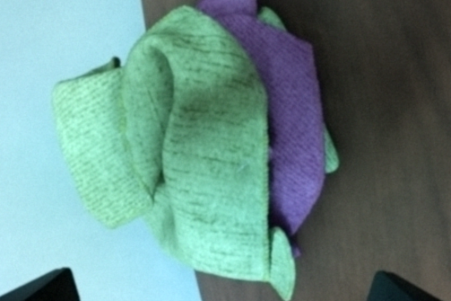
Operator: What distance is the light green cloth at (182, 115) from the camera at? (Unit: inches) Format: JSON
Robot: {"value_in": 6.4}
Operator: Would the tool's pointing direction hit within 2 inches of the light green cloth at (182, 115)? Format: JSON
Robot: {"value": true}
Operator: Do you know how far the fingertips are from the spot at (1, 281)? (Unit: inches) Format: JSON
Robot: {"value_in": 12.6}
